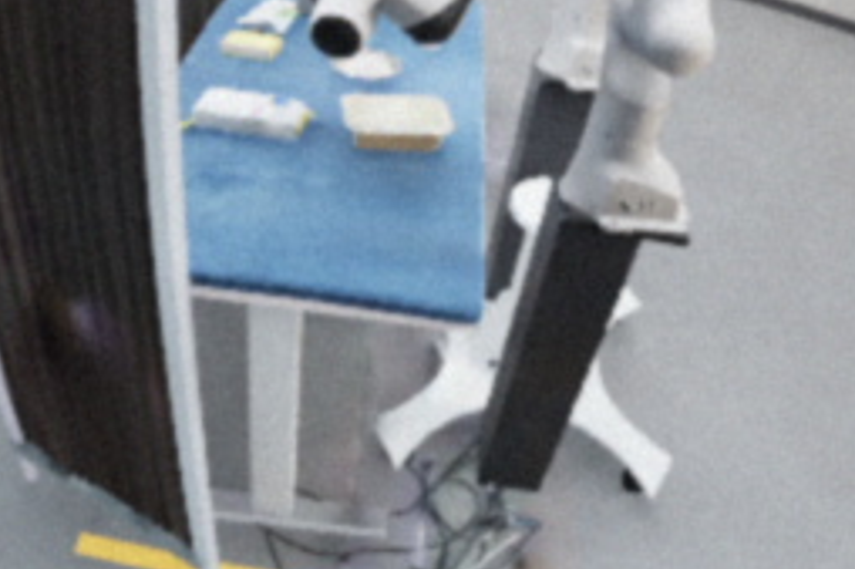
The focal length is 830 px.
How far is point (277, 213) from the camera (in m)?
1.188
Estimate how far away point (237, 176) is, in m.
1.241
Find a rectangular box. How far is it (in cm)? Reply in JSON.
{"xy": [392, 112], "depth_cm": 137.7}
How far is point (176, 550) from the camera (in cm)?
145.3
